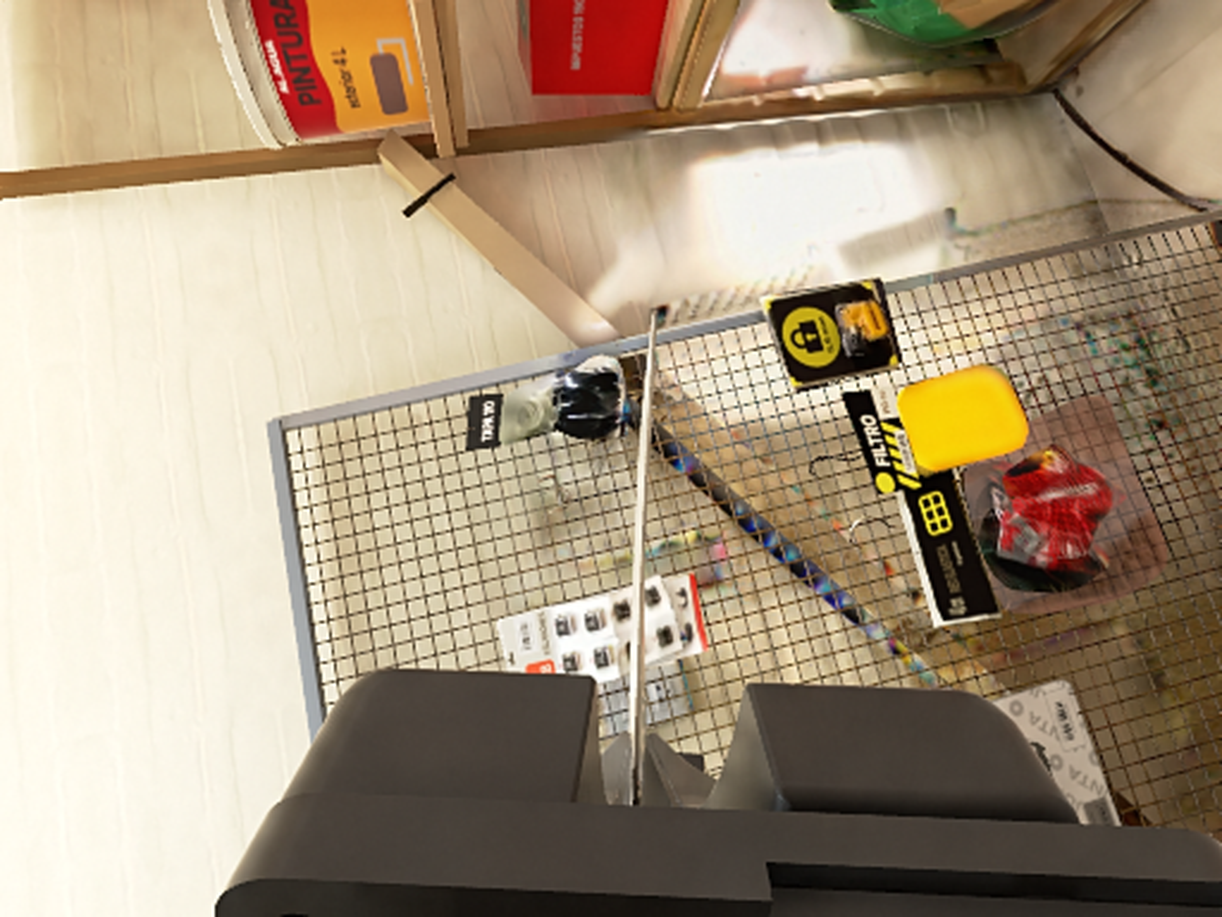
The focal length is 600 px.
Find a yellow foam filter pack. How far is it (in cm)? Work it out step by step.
Location: (903, 428)
Edge pixels: (861, 446), (1014, 388)
Apparent size = √((1014 - 861)² + (446 - 388)²) = 164 px
Real size ≈ 23.2 cm
Depth = focal length × real size / apparent size = 600 × 23.2 / 164 = 84.9 cm
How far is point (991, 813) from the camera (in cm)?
3.8
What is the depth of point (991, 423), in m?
0.812
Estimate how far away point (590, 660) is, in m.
0.723
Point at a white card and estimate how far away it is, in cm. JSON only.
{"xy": [695, 645], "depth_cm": 76.5}
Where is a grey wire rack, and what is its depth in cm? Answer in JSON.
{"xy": [719, 328], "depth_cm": 84.8}
